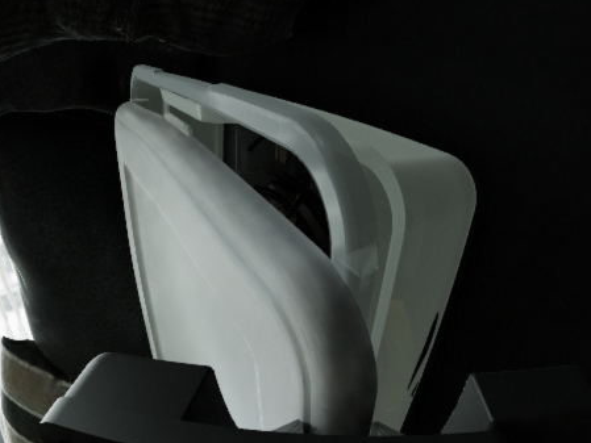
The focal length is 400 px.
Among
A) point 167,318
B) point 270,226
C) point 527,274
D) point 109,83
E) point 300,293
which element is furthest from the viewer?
point 109,83

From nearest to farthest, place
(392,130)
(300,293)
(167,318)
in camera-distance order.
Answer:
(300,293)
(392,130)
(167,318)

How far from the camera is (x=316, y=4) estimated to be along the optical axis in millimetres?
315

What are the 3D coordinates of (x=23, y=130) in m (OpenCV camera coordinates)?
(-0.387, -0.127, 0.473)

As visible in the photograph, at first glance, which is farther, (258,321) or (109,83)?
(109,83)

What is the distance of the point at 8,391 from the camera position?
606 millimetres

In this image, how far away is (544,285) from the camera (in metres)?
0.20

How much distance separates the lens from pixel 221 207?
0.17 meters

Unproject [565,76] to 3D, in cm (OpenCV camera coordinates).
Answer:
(14.0, -7.7, 16.9)

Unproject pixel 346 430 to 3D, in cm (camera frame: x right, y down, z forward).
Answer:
(1.7, 7.5, 13.1)

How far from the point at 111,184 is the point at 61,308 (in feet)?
0.76

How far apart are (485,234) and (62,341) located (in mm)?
699

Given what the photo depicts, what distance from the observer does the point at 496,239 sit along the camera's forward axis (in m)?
0.23

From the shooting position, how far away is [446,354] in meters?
0.28

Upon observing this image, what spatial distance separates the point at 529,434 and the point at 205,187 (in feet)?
0.56

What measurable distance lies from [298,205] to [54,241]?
423mm

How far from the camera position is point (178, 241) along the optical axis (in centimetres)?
28.0

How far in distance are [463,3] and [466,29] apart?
17 mm

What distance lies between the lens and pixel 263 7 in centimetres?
25.3

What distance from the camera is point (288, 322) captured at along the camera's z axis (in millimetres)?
132

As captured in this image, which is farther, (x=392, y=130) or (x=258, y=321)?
(x=392, y=130)

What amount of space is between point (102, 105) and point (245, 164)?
0.23 meters
